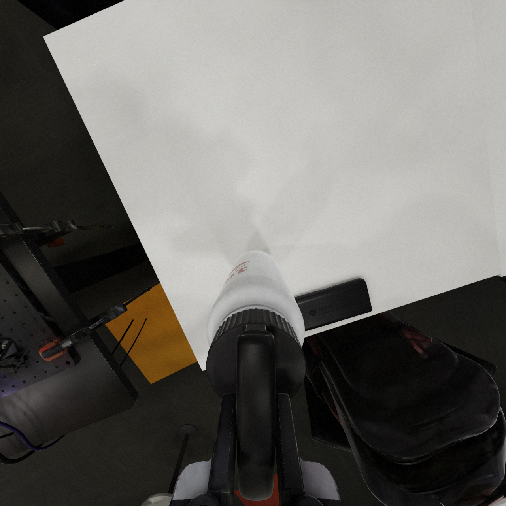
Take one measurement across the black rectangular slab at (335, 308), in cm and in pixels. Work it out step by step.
True size ~ 8.5 cm
Endpoints: (329, 287), (339, 321)
Size in pixels = sqrt((339 - 329)**2 + (321 - 287)**2) = 35 px
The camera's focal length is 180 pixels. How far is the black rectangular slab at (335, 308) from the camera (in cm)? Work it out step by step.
Distance = focal length * true size / size in pixels = 180 * 8.5 / 35 = 43.7 cm
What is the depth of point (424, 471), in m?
0.311
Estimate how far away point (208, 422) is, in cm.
140.7
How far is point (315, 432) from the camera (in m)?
0.480
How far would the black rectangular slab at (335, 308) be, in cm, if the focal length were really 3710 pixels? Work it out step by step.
Distance = focal length * true size / size in pixels = 3710 * 8.5 / 35 = 901.0 cm
